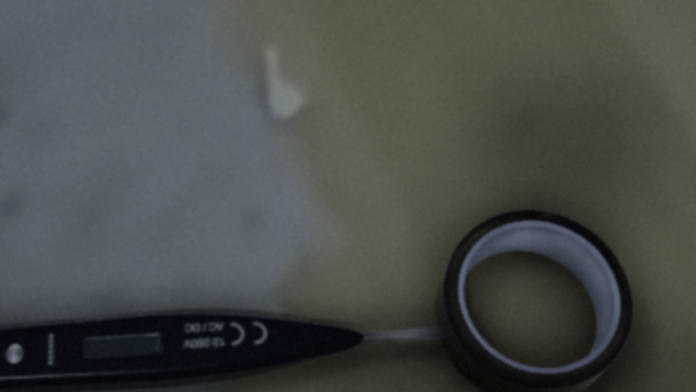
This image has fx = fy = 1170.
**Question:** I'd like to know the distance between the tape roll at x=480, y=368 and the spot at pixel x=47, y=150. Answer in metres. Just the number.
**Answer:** 0.133

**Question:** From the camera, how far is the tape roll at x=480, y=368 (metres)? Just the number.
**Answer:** 0.298

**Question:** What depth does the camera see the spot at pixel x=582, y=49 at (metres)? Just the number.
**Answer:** 0.363

